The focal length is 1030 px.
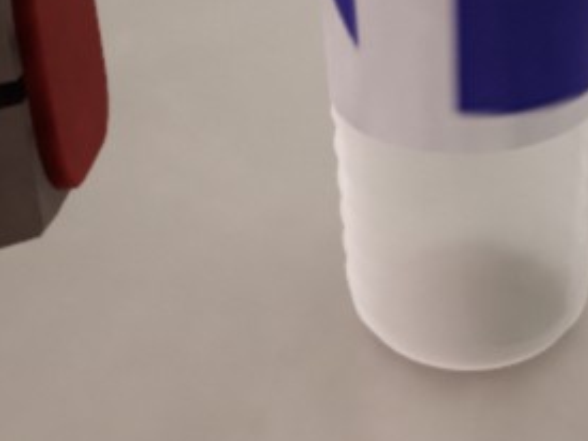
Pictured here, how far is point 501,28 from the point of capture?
0.18 metres

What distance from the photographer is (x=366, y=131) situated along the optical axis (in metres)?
0.21

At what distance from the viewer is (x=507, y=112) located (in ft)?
0.64

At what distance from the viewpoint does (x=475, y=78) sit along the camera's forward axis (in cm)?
19.1

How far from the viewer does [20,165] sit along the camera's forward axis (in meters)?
0.12

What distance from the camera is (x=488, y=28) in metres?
0.18

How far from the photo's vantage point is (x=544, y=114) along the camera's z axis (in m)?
0.20

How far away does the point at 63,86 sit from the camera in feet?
0.41
